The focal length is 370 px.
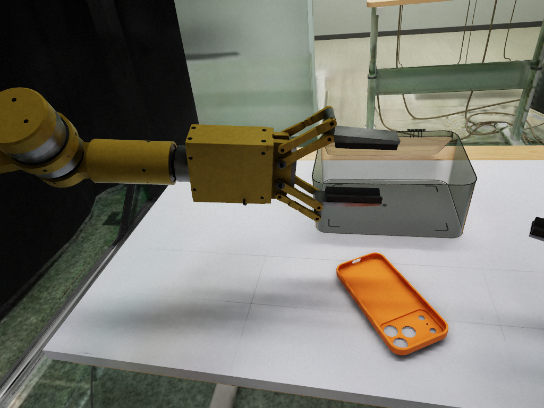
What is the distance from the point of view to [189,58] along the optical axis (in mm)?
2026

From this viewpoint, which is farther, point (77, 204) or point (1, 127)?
point (77, 204)

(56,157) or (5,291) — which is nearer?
(56,157)

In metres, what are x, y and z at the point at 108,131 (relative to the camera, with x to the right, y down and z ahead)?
(-0.781, -0.345, 1.779)

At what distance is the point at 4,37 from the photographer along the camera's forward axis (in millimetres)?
1219

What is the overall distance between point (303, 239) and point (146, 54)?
1381 mm

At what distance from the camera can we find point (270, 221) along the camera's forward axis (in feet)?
2.124

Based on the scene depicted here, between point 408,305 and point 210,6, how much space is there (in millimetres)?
1835

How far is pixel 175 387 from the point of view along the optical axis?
3.567ft

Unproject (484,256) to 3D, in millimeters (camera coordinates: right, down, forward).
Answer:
(300, 74, 527)

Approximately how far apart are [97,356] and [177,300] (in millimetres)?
117

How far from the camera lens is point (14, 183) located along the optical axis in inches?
51.48

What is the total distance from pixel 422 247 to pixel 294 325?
231mm

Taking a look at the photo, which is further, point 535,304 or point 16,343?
point 16,343

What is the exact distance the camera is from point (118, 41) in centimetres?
147.2

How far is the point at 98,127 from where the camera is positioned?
1.732 meters

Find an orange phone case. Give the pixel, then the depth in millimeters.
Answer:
(377, 294), 490 millimeters

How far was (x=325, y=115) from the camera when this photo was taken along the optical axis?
1.292 ft
